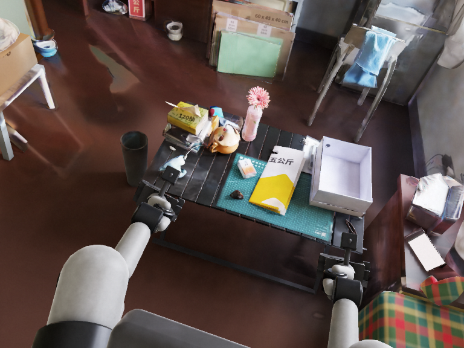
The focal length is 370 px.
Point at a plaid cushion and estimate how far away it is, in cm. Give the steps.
Pixel: (442, 289)
Edges: (440, 305), (441, 279)
Apparent size = √((441 − 440)² + (305 − 279)²) = 26 px
Physical size ≈ 8.5 cm
Distance from the camera = focal length × physical size / apparent size = 370 × 8.5 / 26 = 121.0 cm
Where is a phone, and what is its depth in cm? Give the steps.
Pixel: (418, 240)
Edges: (416, 256), (433, 245)
Apparent size = √((433 − 416)² + (256 − 245)²) = 20 px
Physical size ≈ 7.2 cm
Distance from the camera = focal length × physical size / apparent size = 370 × 7.2 / 20 = 133.2 cm
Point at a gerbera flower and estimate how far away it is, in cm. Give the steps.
Pixel: (259, 101)
Edges: (248, 91), (267, 102)
Apparent size = √((267 − 248)² + (102 − 91)²) = 22 px
Physical size ≈ 8.6 cm
Distance from the camera = focal length × physical size / apparent size = 370 × 8.6 / 22 = 144.6 cm
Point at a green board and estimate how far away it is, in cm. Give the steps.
Pixel: (260, 58)
Edges: (218, 50), (276, 63)
Apparent size = √((276 − 218)² + (63 − 50)²) = 59 px
Physical size ≈ 41.3 cm
Distance from the camera = focal length × physical size / apparent size = 370 × 41.3 / 59 = 259.0 cm
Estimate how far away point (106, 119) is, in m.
2.263
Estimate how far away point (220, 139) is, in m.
1.511
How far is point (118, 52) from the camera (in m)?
2.710
